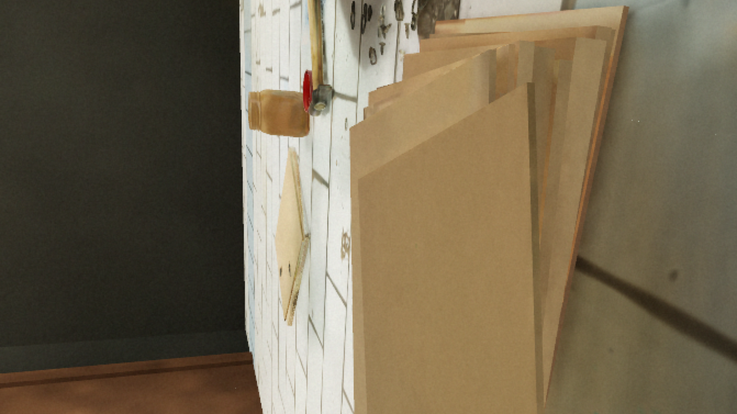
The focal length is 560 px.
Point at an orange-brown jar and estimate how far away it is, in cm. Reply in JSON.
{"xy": [292, 122], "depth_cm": 90.4}
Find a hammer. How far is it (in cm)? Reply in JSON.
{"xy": [313, 17], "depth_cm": 79.0}
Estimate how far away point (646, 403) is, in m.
0.244
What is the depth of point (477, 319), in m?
0.226
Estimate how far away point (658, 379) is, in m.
0.236
